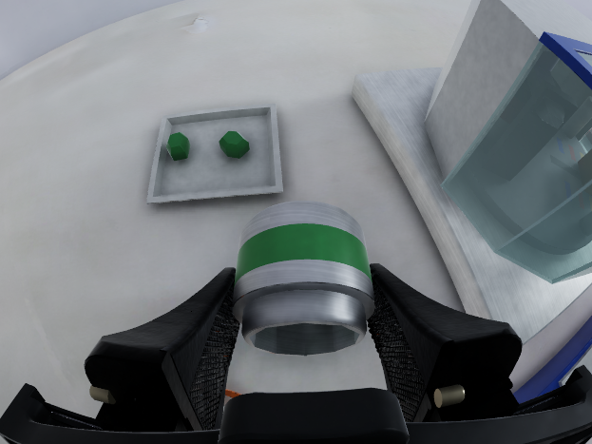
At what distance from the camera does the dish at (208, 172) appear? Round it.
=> About 0.19 m
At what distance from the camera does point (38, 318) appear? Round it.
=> About 0.14 m
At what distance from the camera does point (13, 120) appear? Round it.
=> About 0.22 m
